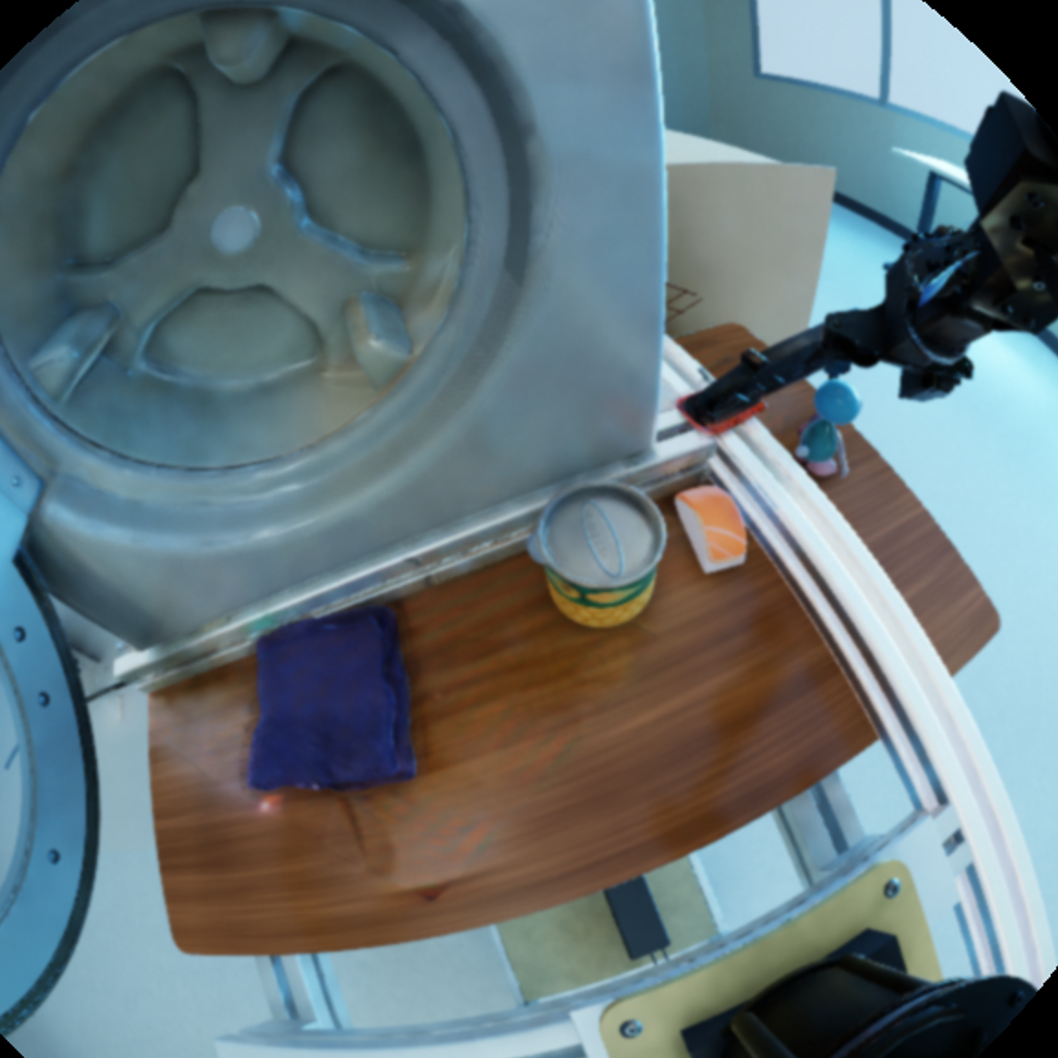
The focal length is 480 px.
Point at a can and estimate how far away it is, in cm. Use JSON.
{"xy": [587, 600], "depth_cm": 23.9}
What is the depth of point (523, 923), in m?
0.631
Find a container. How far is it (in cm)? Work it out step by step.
Location: (604, 527)
Edge pixels: (544, 506), (658, 562)
Size in pixels = sqrt((658 - 544)^2 + (562 - 506)^2) = 127 px
Actual size: about 6.7 cm
Depth = focal length * actual size / size in pixels = 480 * 6.7 / 127 = 25.3 cm
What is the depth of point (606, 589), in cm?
22.6
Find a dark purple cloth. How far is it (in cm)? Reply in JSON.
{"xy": [334, 719], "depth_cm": 24.7}
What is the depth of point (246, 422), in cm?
26.0
